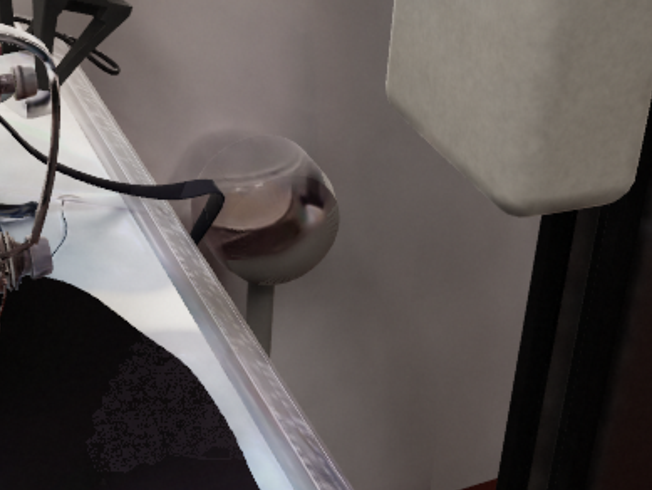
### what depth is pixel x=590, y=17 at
65.4cm.

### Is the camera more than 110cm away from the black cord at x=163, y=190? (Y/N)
N.

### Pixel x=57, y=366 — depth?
68.2cm.

